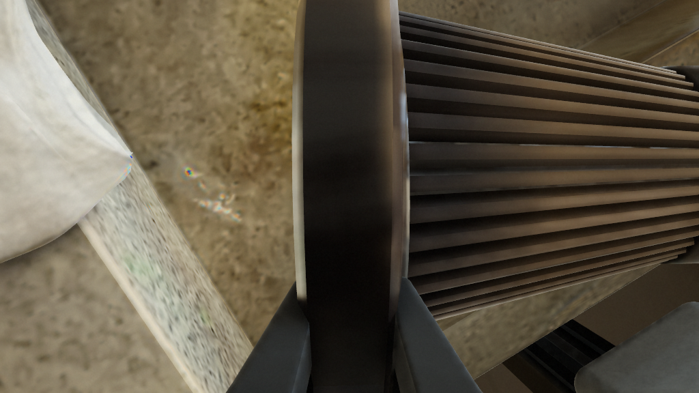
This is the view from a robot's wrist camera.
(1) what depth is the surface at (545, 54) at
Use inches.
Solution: approximately 4.4 in
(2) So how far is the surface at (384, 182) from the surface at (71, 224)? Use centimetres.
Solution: approximately 16.0 cm
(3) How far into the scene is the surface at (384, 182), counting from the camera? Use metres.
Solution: approximately 0.072 m
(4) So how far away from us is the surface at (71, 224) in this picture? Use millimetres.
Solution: approximately 195 mm
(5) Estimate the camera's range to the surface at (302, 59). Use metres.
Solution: approximately 0.073 m
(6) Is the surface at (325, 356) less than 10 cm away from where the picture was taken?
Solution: yes
